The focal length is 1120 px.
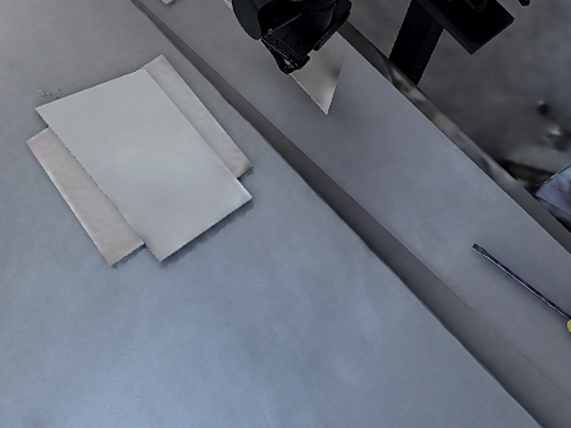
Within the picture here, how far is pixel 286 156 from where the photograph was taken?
1435 millimetres

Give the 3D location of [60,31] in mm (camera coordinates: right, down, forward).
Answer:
(-288, -235, 1447)

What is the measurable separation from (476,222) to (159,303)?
0.418 m

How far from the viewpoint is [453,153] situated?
1.466 meters

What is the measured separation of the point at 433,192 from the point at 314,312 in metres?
0.236

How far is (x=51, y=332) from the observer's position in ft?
4.261

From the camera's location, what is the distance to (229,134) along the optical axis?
4.654ft

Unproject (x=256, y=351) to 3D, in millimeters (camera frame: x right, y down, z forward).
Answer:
(-34, 161, 1317)

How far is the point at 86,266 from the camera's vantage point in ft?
4.373

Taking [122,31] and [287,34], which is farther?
[122,31]

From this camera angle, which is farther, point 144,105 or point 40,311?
point 144,105

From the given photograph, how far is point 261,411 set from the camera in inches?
50.82

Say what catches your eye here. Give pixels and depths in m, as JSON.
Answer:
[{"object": "light square scrap", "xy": [93, 214], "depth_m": 1.354}, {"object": "offcut", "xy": [165, 200], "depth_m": 1.366}]

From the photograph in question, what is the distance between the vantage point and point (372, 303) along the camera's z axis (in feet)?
4.447

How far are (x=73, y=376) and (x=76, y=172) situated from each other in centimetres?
25.1

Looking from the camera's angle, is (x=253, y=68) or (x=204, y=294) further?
(x=253, y=68)

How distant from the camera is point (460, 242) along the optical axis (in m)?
1.420

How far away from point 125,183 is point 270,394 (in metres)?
0.311
